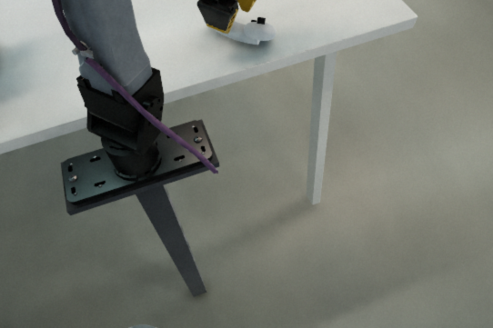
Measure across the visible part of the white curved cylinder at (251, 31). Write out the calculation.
Physical size ≈ 8.7 cm
Edge pixels: (225, 35), (275, 28)
Apparent size = √((275 - 225)² + (35 - 28)²) = 50 px
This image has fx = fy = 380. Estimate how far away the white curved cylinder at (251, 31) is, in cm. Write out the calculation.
Distance from the camera = focal length × physical size / apparent size = 380 × 8.7 / 50 = 66.1 cm
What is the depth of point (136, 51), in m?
0.393
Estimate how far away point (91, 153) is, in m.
0.538
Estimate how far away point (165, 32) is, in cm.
69.2
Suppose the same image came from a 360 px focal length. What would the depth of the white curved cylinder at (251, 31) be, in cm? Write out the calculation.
Distance from the camera = focal length × physical size / apparent size = 360 × 8.7 / 50 = 62.6 cm
